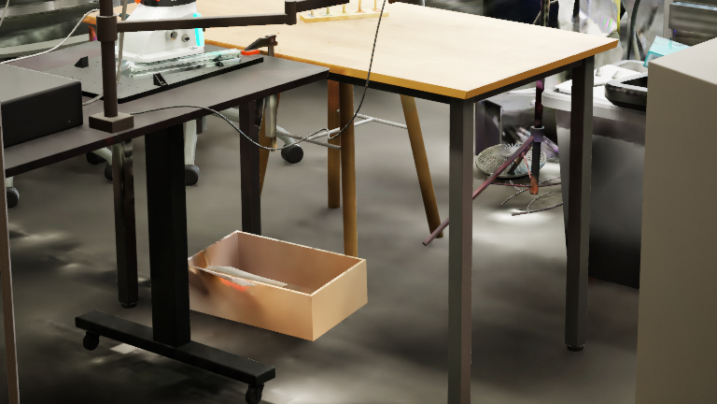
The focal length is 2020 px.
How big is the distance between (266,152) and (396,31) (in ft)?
3.191

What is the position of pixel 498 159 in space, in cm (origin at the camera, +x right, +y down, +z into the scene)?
(43.6, -13.3, 633.0)

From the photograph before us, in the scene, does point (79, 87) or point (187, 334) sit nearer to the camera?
point (79, 87)

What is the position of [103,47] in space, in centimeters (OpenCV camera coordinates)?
(-50.6, -30.6, 401.2)

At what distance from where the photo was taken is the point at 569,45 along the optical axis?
15.476 ft

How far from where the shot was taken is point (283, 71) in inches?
176.89

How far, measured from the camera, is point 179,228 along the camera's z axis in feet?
15.198

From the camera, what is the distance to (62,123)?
4.037 m

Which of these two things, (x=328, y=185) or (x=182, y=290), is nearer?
(x=182, y=290)

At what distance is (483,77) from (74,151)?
98.4cm

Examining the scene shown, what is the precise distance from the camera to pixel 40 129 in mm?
3995

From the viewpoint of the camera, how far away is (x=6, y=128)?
3.923 m

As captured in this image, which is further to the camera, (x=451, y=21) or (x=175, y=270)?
(x=451, y=21)

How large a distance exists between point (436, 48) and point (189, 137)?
5.908ft

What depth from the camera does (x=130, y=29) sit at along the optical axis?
13.153 ft

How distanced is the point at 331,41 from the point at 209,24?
30.46 inches

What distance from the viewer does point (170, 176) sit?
457.6 cm
